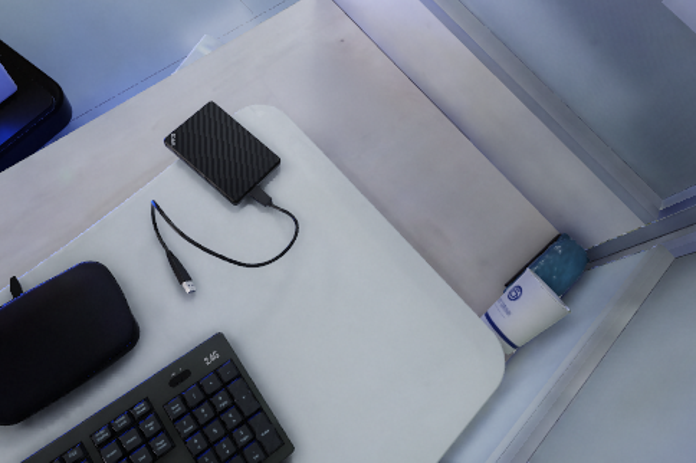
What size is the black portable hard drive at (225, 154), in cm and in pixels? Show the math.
Physical span ≈ 11.7 cm
Edge pixels: (186, 120), (259, 184)
Span in pixels = √((259 - 186)² + (184 - 120)²) = 97 px
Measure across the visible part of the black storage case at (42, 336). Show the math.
Physical span ≈ 12.5 cm
Edge pixels: (10, 284), (75, 389)
Span in pixels = √((75 - 10)² + (389 - 284)²) = 123 px
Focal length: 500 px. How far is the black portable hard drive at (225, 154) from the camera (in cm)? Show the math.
Depth = focal length · physical span / span in pixels = 500 · 11.7 / 97 = 60.3 cm
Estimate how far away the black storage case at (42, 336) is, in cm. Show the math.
Depth = focal length · physical span / span in pixels = 500 · 12.5 / 123 = 50.8 cm
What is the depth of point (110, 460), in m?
0.452
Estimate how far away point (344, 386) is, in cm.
53.7
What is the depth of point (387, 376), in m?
0.550
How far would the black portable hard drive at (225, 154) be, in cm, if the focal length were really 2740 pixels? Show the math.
Depth = focal length · physical span / span in pixels = 2740 · 11.7 / 97 = 330.5 cm
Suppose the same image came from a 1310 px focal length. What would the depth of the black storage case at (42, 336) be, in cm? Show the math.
Depth = focal length · physical span / span in pixels = 1310 · 12.5 / 123 = 133.1 cm
